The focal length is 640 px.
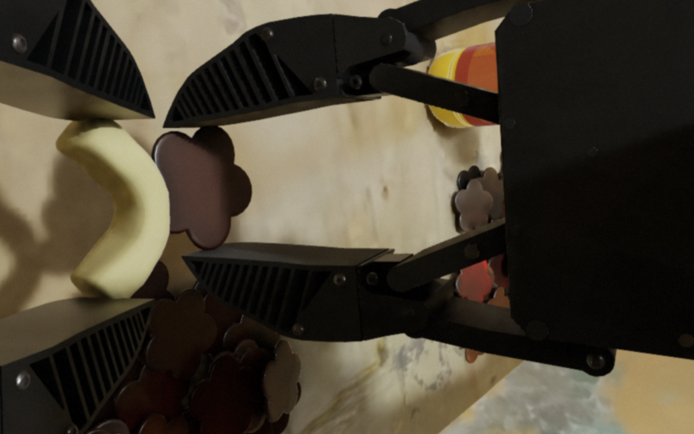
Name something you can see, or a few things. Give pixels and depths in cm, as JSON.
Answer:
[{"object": "dark brown flower-shaped disc", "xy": [180, 329], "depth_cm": 29.2}, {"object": "curved yellow block", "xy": [104, 273], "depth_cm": 17.5}]

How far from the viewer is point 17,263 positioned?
248 mm

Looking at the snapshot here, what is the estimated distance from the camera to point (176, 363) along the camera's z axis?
29.0cm

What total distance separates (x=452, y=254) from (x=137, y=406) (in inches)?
7.03

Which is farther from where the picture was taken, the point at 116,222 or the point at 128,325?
the point at 116,222

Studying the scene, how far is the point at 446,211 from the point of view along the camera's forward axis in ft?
1.537

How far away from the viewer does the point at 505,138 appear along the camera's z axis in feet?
0.476

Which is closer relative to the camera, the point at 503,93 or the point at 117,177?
the point at 503,93

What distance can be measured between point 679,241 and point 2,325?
0.151m

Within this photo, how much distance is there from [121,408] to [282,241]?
0.120 meters

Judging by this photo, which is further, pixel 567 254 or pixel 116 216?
pixel 116 216

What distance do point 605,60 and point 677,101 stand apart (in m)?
0.017

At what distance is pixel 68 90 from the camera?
0.462ft

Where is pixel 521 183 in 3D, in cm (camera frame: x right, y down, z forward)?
(3.9, -0.8, 14.5)

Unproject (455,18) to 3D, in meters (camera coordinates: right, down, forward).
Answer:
(0.028, -0.051, 0.165)

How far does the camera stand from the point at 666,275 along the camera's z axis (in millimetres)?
135

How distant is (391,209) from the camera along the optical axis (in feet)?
1.378

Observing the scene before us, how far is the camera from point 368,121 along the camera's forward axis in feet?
1.315
